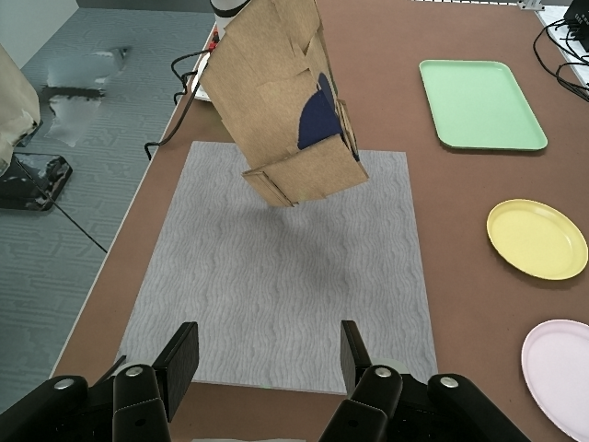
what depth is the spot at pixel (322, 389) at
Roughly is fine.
0.45 m

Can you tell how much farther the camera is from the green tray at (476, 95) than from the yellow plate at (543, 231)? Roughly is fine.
0.26 m

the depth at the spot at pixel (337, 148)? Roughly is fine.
0.42 m

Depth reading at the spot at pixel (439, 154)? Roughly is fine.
0.84 m

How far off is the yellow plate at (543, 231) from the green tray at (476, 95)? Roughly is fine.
0.46 m

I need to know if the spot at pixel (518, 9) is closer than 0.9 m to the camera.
No

